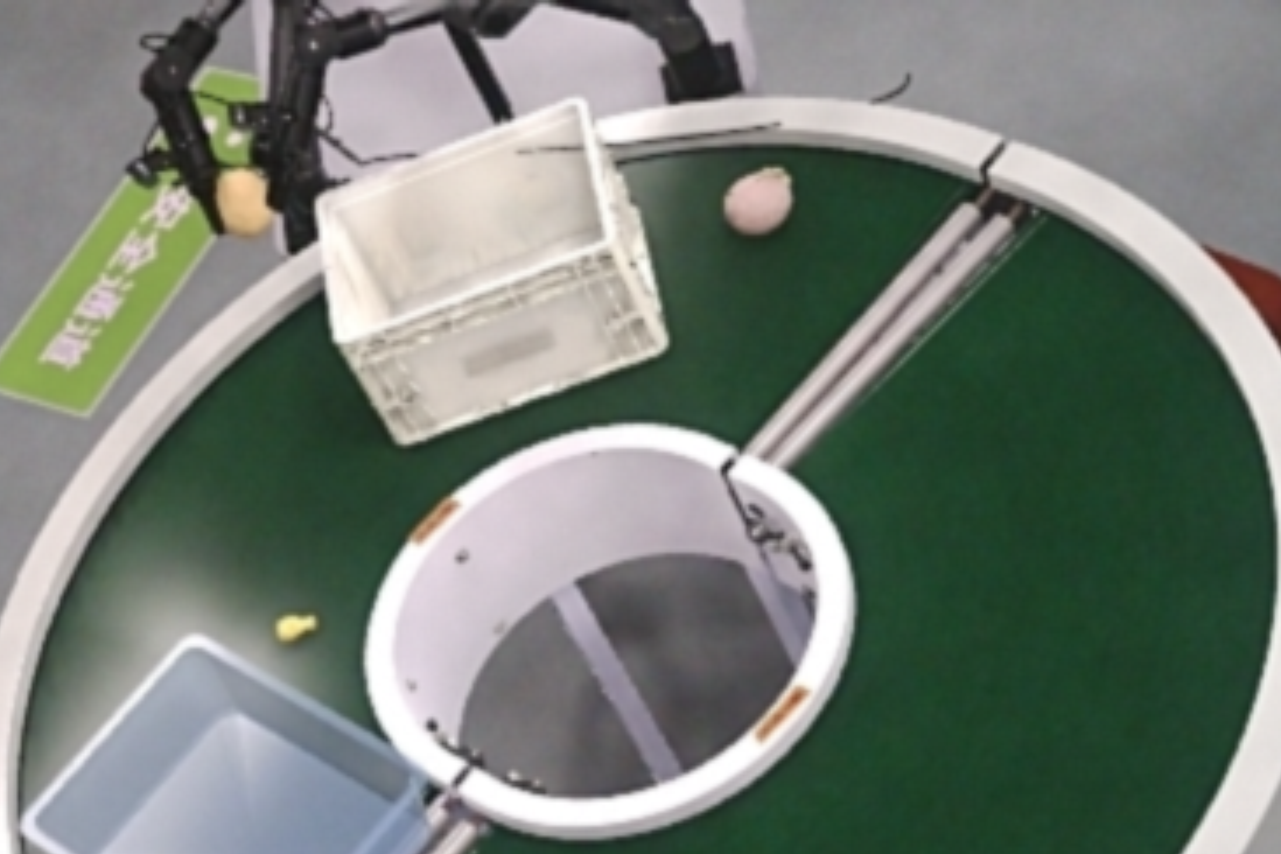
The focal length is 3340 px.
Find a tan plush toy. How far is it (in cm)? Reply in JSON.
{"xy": [236, 190], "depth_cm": 458.9}
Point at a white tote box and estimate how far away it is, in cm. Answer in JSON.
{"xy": [432, 271], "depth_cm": 472.6}
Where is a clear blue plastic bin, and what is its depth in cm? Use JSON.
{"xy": [236, 827], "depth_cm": 431.5}
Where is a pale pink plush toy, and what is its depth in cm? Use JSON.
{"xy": [743, 197], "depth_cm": 451.8}
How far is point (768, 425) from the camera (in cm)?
437.1
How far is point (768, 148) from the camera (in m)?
4.665
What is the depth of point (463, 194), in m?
4.622
